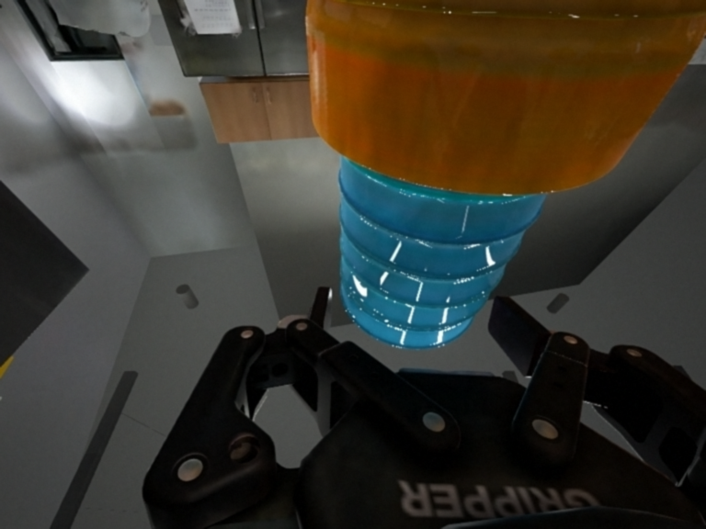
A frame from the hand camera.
checking depth order, the blue cup at column 370, row 301 or the orange plastic tumbler at column 581, row 96 nearer the camera? Format: JSON
Answer: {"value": "orange plastic tumbler"}
Depth-wise, the spot at column 498, row 394 or the spot at column 95, row 5: which comes first? Format: JSON
Answer: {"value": "spot at column 498, row 394"}
Estimate depth: the spot at column 326, row 365. (in centimetres) Round it. Format: JSON
Answer: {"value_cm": 8}
does the camera sit more than 9 centimetres from the spot at column 404, row 505
Format: JSON
Answer: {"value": false}
